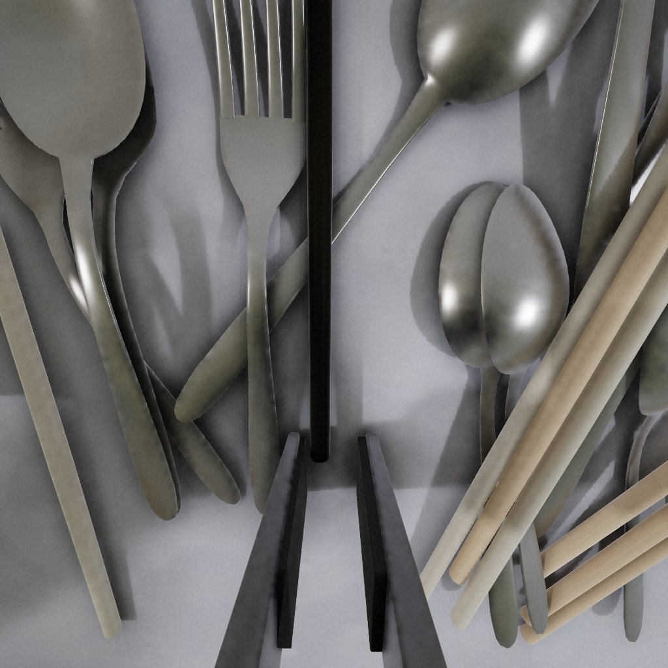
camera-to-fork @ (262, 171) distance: 9cm
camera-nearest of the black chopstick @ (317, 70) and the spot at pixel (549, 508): the black chopstick @ (317, 70)
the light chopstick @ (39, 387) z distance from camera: 10cm
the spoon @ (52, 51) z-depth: 8cm
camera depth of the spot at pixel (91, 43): 8cm
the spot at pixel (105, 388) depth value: 12cm
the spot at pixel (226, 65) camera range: 8cm
